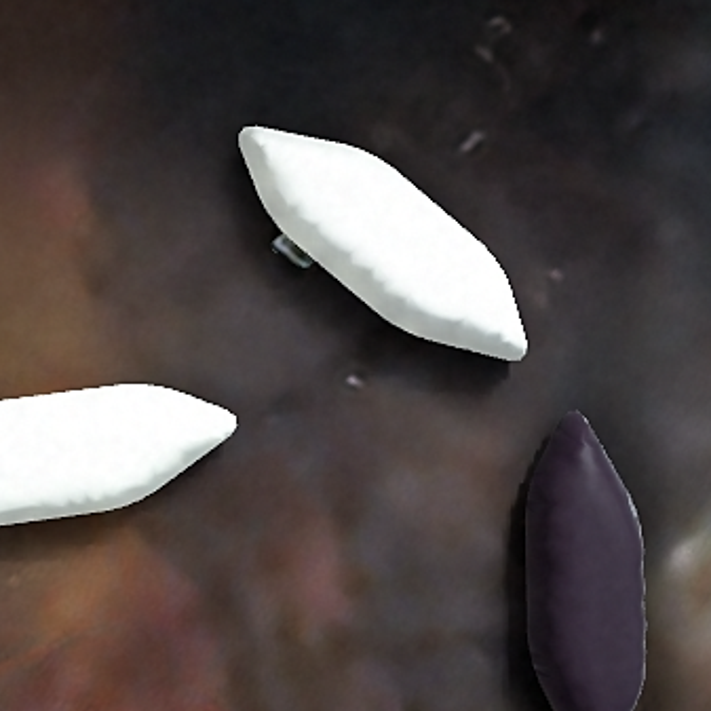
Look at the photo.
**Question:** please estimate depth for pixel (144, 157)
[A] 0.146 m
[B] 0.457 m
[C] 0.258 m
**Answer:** [C]

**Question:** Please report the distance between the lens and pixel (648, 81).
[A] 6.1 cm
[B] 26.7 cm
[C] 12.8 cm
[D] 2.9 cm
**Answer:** [B]

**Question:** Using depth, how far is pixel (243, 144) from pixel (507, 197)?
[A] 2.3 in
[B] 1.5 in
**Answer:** [A]

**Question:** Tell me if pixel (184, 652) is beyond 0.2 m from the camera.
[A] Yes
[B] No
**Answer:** [A]

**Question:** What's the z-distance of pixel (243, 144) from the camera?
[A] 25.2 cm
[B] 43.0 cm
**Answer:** [A]

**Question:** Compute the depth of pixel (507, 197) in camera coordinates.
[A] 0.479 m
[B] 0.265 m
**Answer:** [B]

